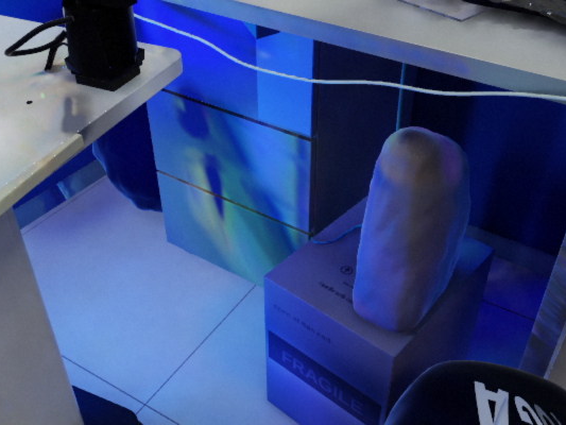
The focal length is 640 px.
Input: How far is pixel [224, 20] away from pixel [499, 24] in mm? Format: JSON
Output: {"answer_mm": 472}
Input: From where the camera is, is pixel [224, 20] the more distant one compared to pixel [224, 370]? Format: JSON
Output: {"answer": false}
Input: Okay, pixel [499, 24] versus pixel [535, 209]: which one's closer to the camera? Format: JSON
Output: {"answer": "pixel [499, 24]"}
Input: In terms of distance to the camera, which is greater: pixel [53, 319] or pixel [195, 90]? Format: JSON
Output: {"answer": "pixel [53, 319]"}
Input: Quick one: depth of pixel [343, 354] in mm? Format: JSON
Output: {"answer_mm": 957}
